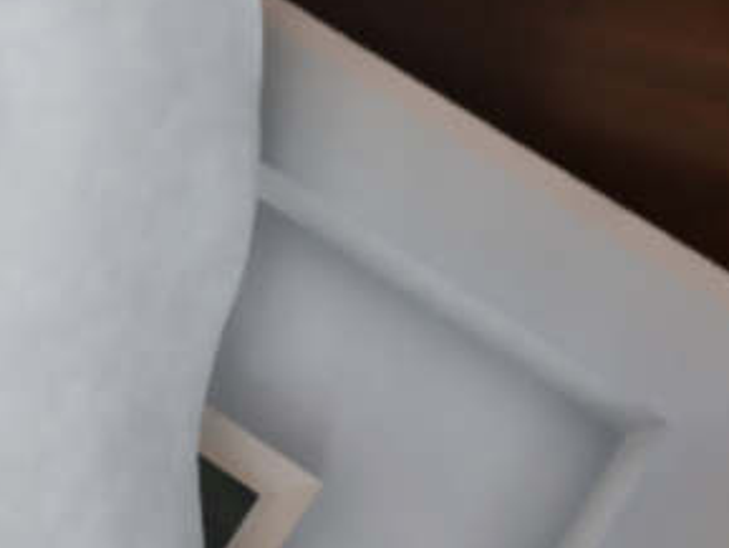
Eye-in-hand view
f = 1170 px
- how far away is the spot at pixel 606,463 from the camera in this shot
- 17.3 cm.
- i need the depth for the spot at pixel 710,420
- Roughly 15.7 cm.
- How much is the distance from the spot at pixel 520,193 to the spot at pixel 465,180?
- Looks like 0.8 cm.
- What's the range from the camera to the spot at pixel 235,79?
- It's about 14.8 cm away.
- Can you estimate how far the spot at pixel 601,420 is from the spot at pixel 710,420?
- Best guess: 2.0 cm.
